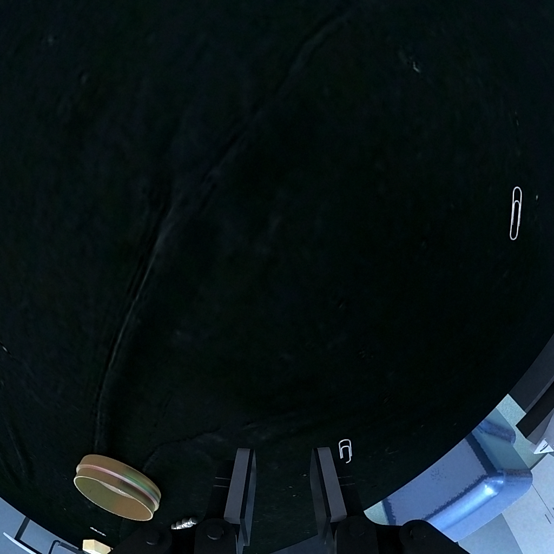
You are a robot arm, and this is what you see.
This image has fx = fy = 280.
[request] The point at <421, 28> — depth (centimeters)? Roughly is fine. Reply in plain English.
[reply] The distance from the camera to the point at <421, 28> is 8 cm.
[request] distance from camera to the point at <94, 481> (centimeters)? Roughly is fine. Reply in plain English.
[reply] The estimated depth of the point at <94, 481> from the camera is 17 cm.
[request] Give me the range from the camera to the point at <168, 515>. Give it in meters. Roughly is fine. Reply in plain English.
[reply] The z-distance from the camera to the point at <168, 515> is 0.19 m.
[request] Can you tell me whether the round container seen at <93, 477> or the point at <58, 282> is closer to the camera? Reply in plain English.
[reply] The round container seen at <93, 477> and the point at <58, 282> differ in depth, and the closer of them is the point at <58, 282>.
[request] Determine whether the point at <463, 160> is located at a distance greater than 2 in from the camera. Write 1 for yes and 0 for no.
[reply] 1
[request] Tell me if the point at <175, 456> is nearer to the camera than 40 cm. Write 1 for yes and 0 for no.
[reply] 1
